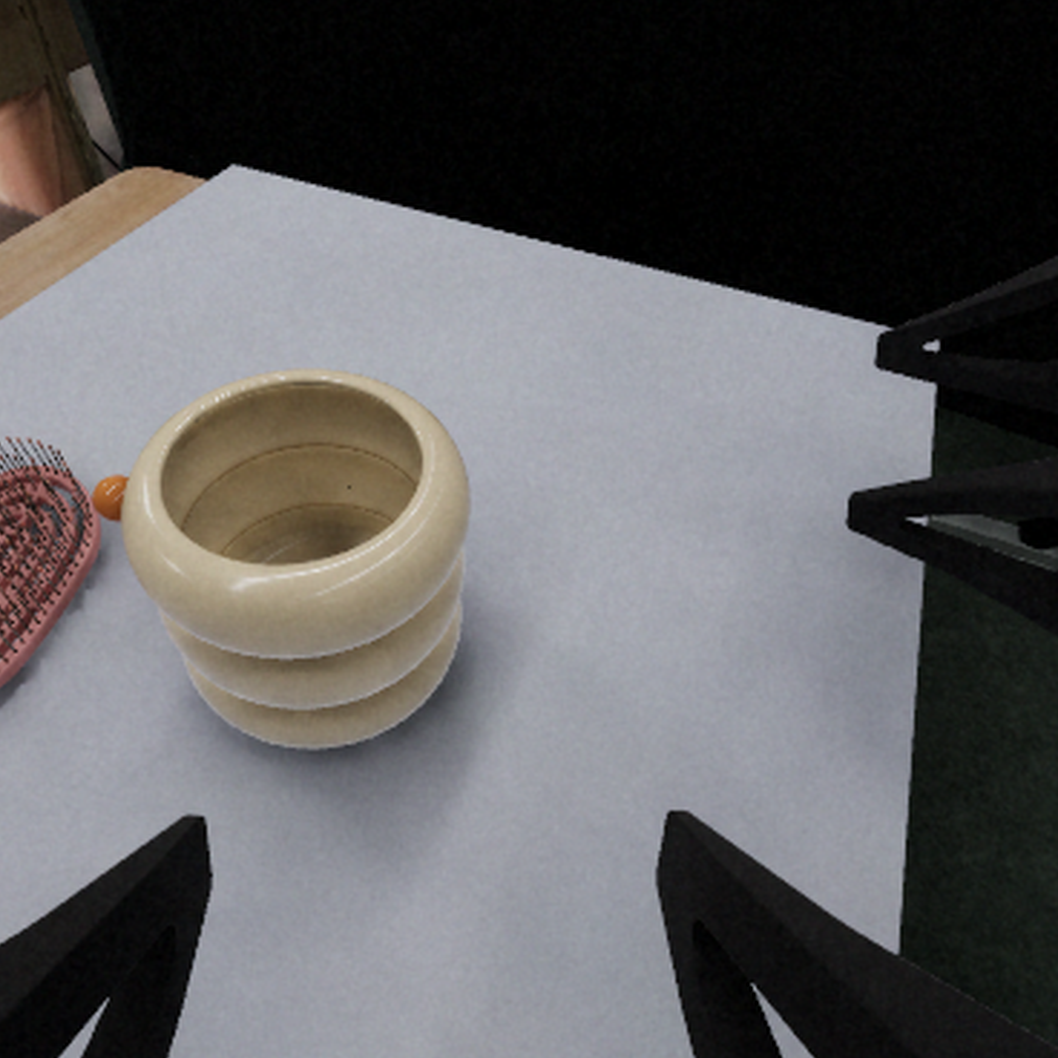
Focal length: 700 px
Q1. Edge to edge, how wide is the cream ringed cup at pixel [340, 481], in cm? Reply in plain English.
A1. In reality, the cream ringed cup at pixel [340, 481] is 10.3 centimeters wide.

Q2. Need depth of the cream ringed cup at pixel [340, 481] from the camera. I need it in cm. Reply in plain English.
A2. The cream ringed cup at pixel [340, 481] has a depth from the camera of 27.8 centimeters.

